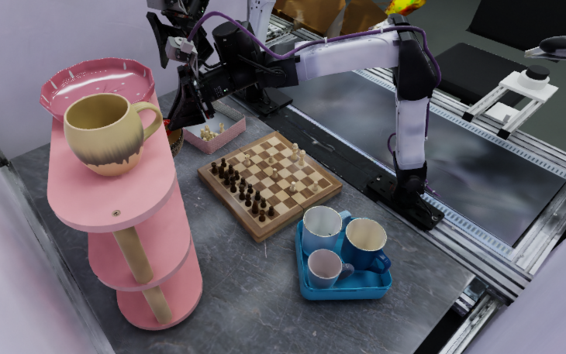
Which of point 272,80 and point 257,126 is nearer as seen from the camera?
point 272,80

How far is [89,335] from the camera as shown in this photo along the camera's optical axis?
0.71 metres

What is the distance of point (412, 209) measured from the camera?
94.1 centimetres

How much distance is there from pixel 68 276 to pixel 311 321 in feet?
1.84

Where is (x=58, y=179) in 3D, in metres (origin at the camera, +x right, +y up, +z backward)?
(-0.325, -0.003, -0.497)

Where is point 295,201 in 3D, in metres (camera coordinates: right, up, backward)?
(0.029, -0.064, -0.931)

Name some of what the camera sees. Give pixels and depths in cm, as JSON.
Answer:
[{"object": "light blue mug", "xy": [322, 228], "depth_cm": 85.7}, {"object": "dark blue mug", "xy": [361, 257], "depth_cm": 75.8}, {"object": "grey mug", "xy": [322, 273], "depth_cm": 80.6}]

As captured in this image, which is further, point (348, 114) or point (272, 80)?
point (348, 114)

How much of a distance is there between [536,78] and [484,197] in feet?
1.92

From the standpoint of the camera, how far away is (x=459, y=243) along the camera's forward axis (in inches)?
35.81

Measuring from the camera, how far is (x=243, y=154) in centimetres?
104.7

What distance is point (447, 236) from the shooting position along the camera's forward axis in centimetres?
92.4

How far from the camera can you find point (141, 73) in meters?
0.67

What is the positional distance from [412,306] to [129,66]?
0.76 meters

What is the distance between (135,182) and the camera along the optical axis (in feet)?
1.64

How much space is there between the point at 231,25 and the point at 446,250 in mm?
700

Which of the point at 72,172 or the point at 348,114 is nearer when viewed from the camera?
the point at 72,172

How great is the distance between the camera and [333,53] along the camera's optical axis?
0.66 metres
